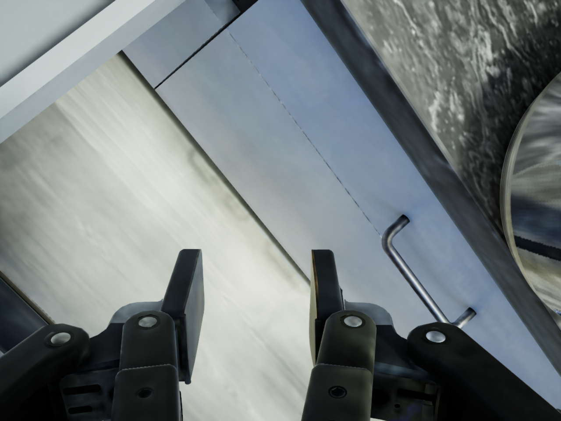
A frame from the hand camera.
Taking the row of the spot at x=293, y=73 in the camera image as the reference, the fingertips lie below it.
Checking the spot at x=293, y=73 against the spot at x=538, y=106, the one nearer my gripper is the spot at x=538, y=106.
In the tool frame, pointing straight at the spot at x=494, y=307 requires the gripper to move down.
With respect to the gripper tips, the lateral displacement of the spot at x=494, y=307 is 0.165 m right.
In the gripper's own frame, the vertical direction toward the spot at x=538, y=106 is up.
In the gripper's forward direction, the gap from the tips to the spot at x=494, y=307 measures 0.207 m.
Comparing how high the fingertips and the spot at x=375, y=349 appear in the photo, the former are higher.
